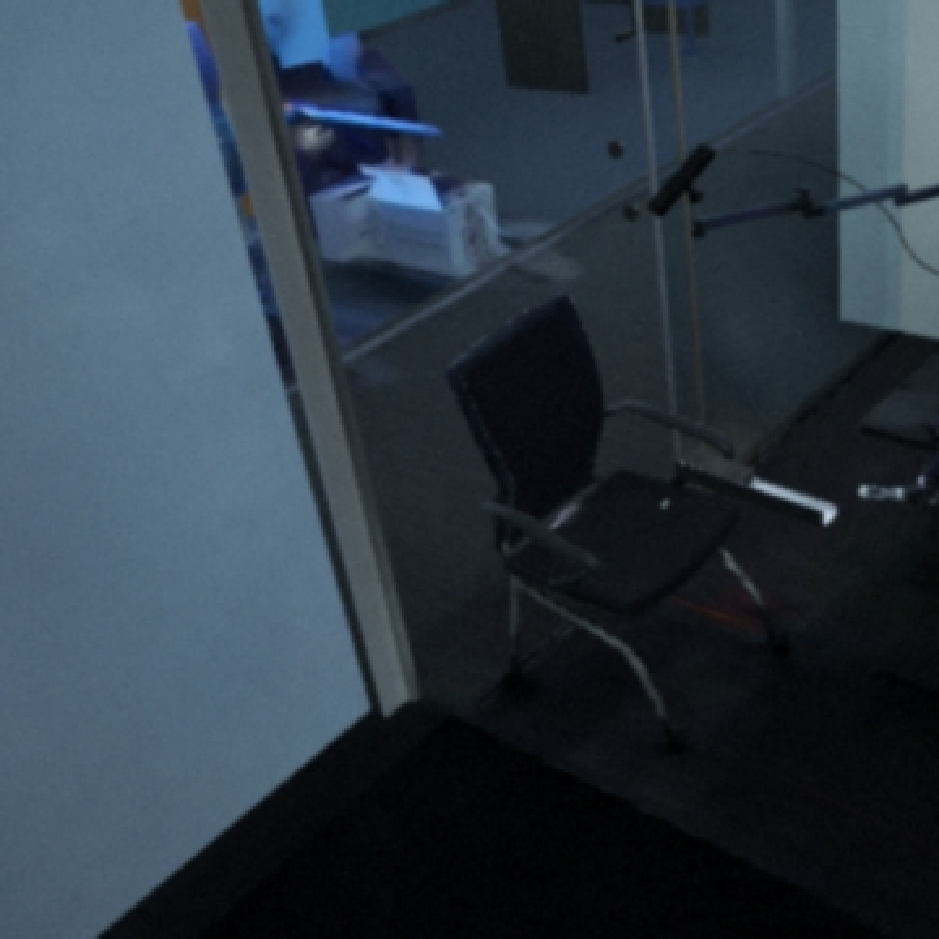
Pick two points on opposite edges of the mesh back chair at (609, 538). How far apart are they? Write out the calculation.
Physical size ≈ 112.5 cm
Endpoints: (542, 303), (672, 753)
Size in pixels = √((672 - 542)² + (753 - 303)²) = 468 px
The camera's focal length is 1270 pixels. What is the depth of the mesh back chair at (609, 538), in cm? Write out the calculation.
Depth = focal length × physical size / size in pixels = 1270 × 112.5 / 468 = 305.3 cm
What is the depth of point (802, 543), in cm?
366.6
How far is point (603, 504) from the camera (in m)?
3.23
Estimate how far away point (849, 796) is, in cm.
284.1
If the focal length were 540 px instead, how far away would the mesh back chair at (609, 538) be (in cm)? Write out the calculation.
Depth = focal length × physical size / size in pixels = 540 × 112.5 / 468 = 129.8 cm
